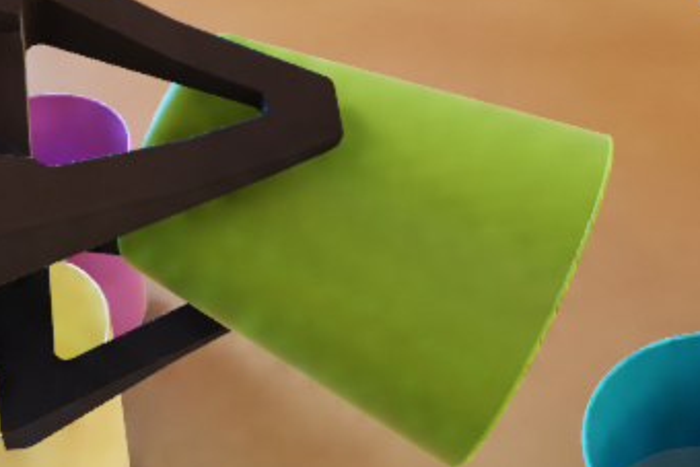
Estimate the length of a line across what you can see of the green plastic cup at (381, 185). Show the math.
Actual size ≈ 6.4 cm
Endpoints: (292, 367), (430, 87)
Size in pixels = √((430 − 292)² + (367 − 87)²) = 312 px
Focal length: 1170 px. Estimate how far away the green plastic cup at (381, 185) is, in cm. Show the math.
Depth = focal length × actual size ÷ size in pixels = 1170 × 6.4 ÷ 312 = 24.0 cm
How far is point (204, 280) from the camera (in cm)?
23.8
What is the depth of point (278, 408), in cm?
43.5
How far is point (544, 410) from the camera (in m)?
0.415
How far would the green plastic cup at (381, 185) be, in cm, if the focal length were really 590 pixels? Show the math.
Depth = focal length × actual size ÷ size in pixels = 590 × 6.4 ÷ 312 = 12.1 cm
